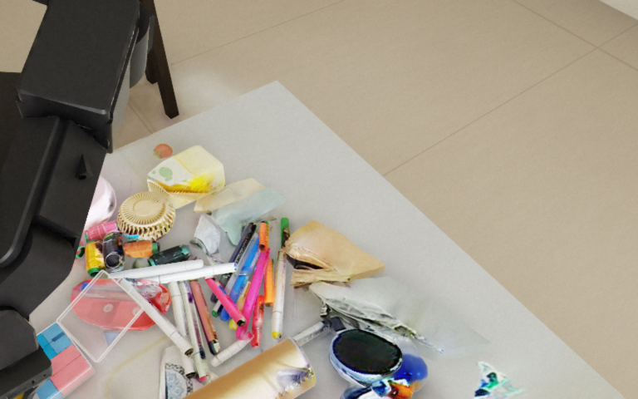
Taking depth into account, what's the distance between the yellow container @ (195,171) and the clear plastic container @ (89,314) (cm)? Answer: approx. 25.0 cm
Compute the depth of the clear plastic container @ (89,314) in camera coordinates. In cm, please. Answer: approx. 63.0 cm
Next, the distance between the marker @ (184,287) and the spot at pixel (154,64). In cm, please. Answer: approx. 88.2 cm
What depth would a depth sensor at the camera report for the spot at pixel (164,84) (cm)? Answer: approx. 139.6 cm
What is the Euclidean distance between the spot at pixel (189,190) and the spot at pixel (90,185) (cm)? Answer: approx. 25.9 cm
